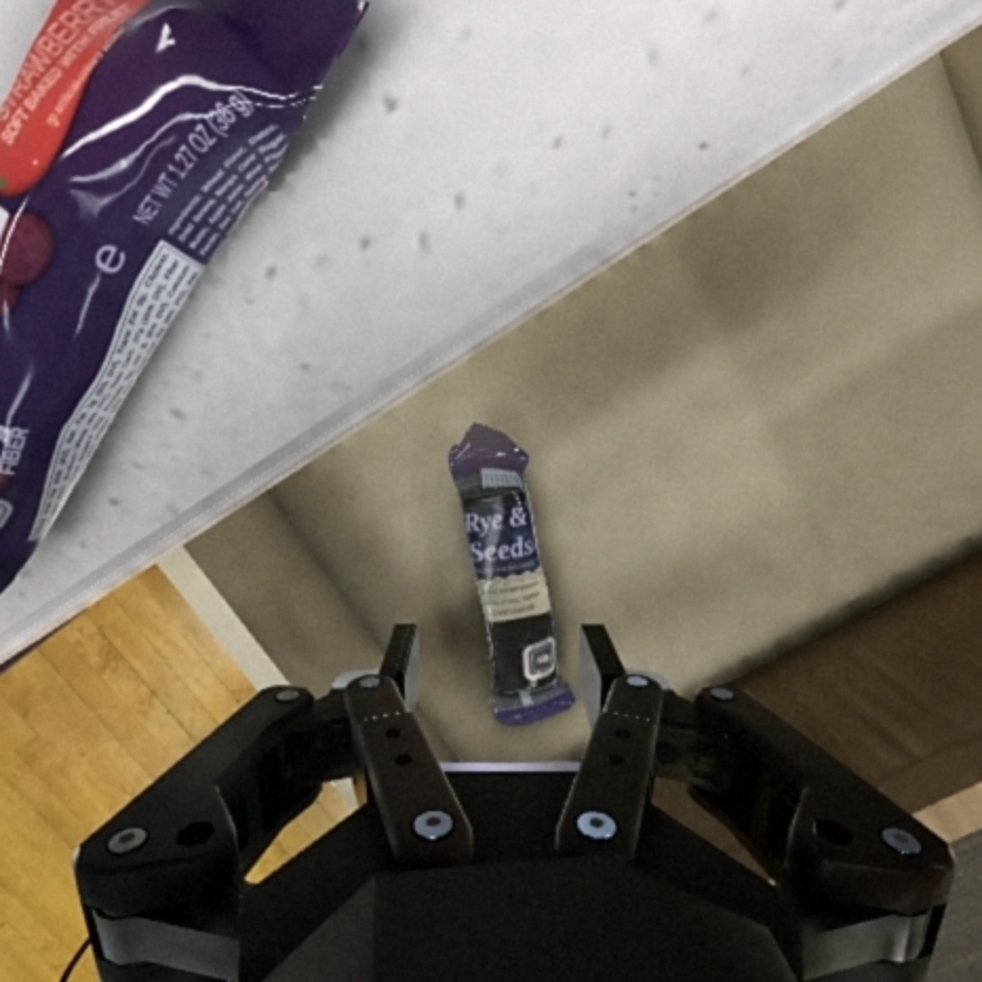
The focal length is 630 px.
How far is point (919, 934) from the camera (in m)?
0.098
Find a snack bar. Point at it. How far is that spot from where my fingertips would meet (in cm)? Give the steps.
Where the fingertips would meet: pixel (498, 650), depth ≈ 19.9 cm
Snack bar: pixel (521, 650), depth ≈ 31.5 cm
Ahead = object depth − fingertip depth = 31.5 − 19.9 = 11.6 cm
Right of the fingertips ≈ 1.4 cm
Down from the fingertips ≈ 1.7 cm
Total distance = √(ahead² + right² + down²) = √(11.6² + 1.4² + 1.7²) = 11.8 cm
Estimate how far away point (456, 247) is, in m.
0.132
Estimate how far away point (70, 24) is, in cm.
10.2
